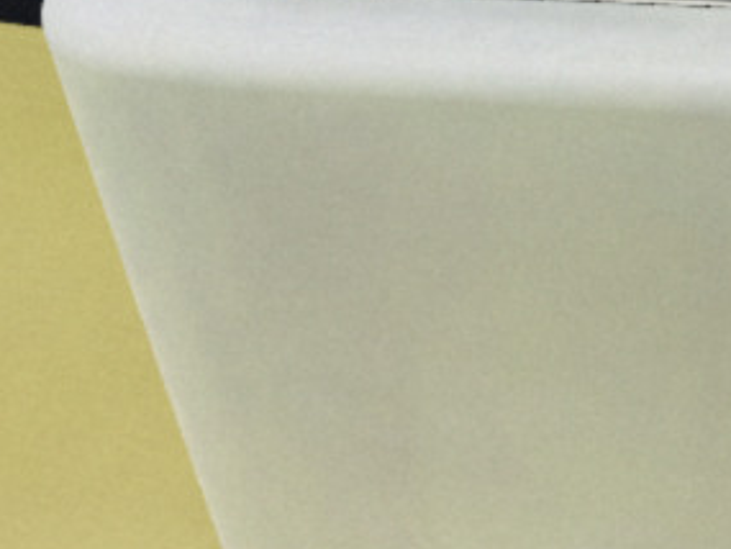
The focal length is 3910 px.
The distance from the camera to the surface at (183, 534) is 0.897 m.
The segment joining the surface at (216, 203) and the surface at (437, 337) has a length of 0.051 m.
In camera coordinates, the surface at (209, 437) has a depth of 0.822 m.
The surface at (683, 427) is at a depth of 0.753 m.
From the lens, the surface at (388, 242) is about 0.754 m away.
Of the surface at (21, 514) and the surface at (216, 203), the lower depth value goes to the surface at (216, 203).
